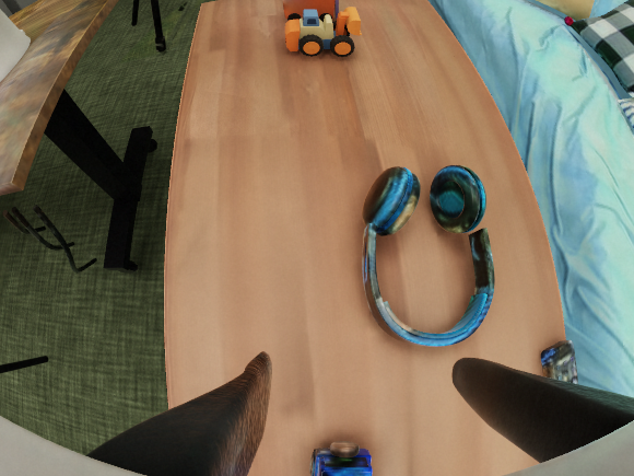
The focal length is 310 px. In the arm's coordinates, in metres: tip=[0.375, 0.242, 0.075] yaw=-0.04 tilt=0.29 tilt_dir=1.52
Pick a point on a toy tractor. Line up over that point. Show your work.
Toy tractor: at (320, 35)
Where the gripper would land: (336, 356)
Error right in the image ≈ -0.015 m
Error up in the image ≈ 0.395 m
Image right, in the arm's axes = (cos(yaw), sin(yaw)) = (cos(-0.04), sin(-0.04)) = (0.999, -0.040)
Image up, in the arm's axes = (-sin(yaw), cos(yaw)) = (0.040, 0.999)
Move = error right × image right + error up × image up = -0.015 × (0.999, -0.040) + 0.395 × (0.040, 0.999) = (0.001, 0.395) m
Target = tip + move = (0.375, 0.242) + (0.001, 0.395) = (0.376, 0.637) m
Distance to move = √(0.001² + 0.395²) = 0.395 m
Lined up to begin with (within 0.02 m)? 0.395 ≥ 0.02, so no
